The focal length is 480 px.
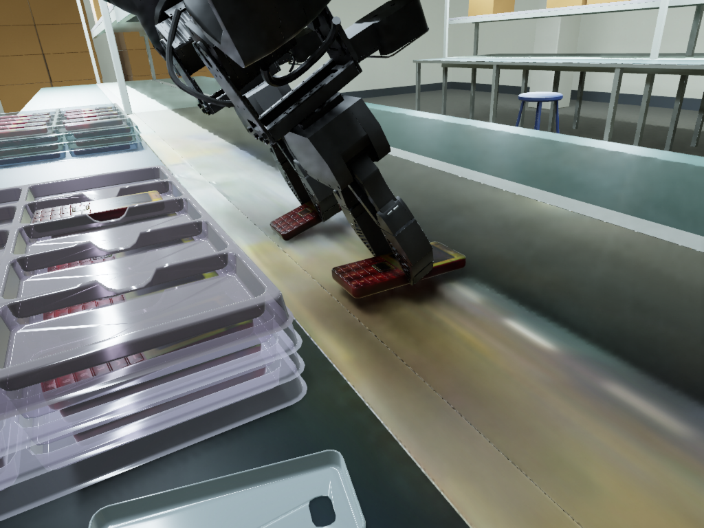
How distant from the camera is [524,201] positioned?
2.390ft

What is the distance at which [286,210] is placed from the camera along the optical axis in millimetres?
746

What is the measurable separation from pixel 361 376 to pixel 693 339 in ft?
0.888

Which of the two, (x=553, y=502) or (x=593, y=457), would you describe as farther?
(x=593, y=457)

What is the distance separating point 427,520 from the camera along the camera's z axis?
0.258m

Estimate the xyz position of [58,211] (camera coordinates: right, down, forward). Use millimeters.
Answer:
(-327, -59, 538)

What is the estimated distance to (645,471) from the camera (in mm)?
277

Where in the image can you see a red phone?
(371, 271)

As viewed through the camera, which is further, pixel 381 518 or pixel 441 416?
pixel 441 416

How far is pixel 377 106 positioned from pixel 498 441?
1701 millimetres

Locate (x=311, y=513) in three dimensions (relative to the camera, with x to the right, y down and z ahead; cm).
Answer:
(-2.2, 13.7, 26.6)

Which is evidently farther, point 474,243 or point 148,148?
point 148,148

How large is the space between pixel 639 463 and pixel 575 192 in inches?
22.32

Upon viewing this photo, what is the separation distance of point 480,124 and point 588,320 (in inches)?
42.29

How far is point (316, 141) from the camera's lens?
37.0 cm

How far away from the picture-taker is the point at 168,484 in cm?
28.8

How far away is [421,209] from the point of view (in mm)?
719

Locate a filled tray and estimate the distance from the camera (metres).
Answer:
(95,134), 1.202 metres

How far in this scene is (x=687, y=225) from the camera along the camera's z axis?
619mm
